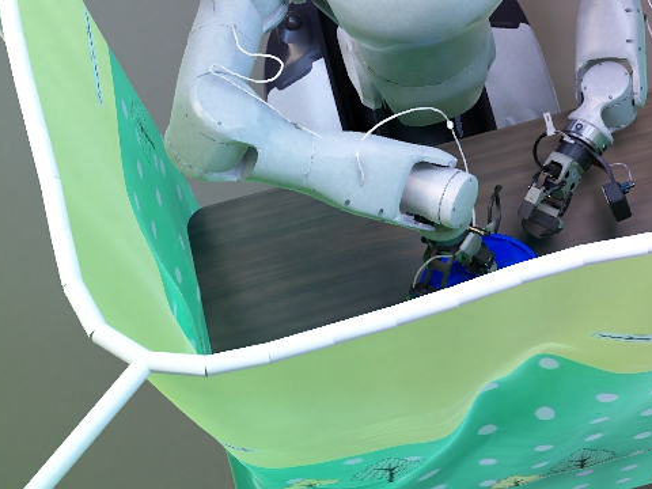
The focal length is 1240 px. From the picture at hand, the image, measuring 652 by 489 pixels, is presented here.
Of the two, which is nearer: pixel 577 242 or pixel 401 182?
pixel 401 182

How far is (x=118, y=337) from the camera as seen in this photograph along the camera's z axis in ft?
3.683

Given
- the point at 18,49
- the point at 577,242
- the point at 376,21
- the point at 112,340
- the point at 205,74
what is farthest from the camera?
the point at 577,242

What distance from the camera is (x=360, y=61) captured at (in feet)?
6.744

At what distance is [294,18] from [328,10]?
1.009 metres

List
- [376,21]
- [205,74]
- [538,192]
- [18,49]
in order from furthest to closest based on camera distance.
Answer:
[538,192] → [376,21] → [205,74] → [18,49]

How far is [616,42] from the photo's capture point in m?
1.951

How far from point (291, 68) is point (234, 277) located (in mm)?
737

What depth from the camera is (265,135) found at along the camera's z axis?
1522 mm

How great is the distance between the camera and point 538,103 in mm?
2603

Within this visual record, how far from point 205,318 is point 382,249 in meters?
0.321

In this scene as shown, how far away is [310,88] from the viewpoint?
2.666 metres

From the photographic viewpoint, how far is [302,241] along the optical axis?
6.971 ft

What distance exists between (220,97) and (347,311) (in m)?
0.654

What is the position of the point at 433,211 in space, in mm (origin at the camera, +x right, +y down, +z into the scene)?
(142, -44, 1628)

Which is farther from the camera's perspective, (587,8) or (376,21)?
(587,8)

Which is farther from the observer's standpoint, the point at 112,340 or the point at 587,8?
the point at 587,8

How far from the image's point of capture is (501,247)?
1840 millimetres

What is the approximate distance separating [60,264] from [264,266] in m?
0.969

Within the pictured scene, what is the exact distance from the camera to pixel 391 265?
6.852 ft

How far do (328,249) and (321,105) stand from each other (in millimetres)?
614

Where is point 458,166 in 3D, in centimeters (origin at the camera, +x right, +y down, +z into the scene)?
(22.9, -13.5, 214.1)

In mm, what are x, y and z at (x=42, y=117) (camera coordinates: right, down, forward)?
(-281, -126, 1225)
